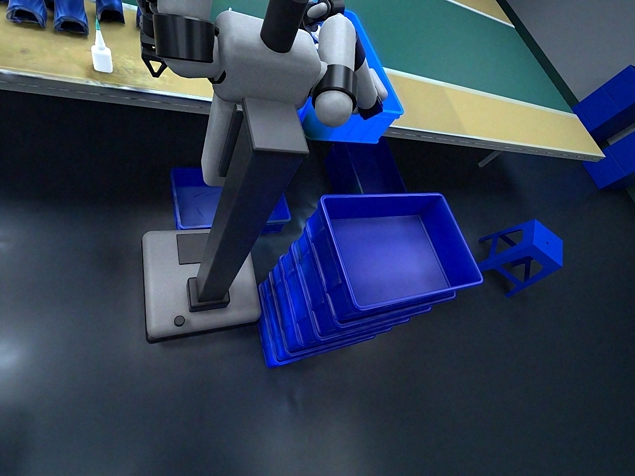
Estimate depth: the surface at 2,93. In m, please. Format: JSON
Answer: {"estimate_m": 1.69}
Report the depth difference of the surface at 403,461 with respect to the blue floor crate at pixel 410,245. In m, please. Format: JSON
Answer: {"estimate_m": 0.34}
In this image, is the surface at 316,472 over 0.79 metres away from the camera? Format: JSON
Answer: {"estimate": true}
